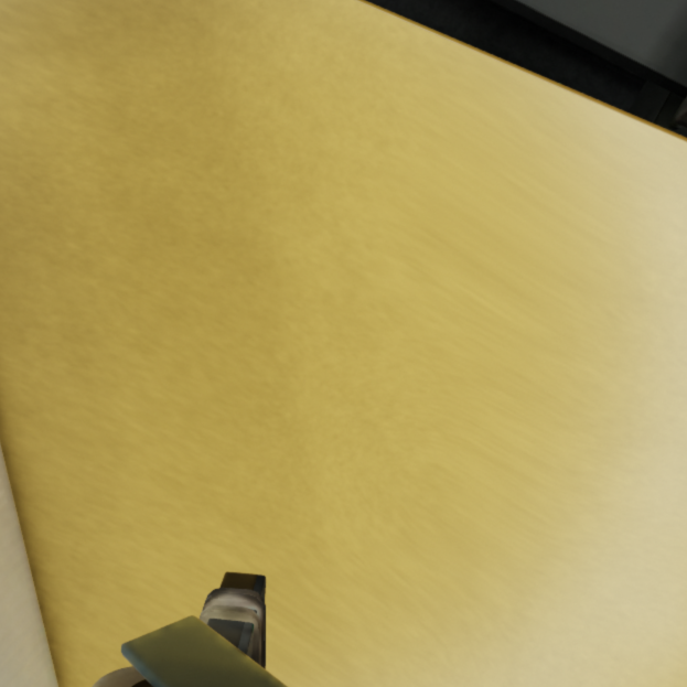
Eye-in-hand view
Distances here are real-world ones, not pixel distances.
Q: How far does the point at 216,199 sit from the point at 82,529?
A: The distance of the point at 82,529 from the point at 216,199 is about 18.5 cm.
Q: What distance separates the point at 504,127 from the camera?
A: Measured from the camera, the point at 504,127 is 43.2 cm away.
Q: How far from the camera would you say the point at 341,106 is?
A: The point at 341,106 has a depth from the camera of 43.7 cm.
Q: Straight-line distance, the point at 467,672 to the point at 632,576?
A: From the point at 467,672 to the point at 632,576 it is 9.7 cm.
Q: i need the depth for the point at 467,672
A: The z-distance from the camera to the point at 467,672 is 45.7 cm.
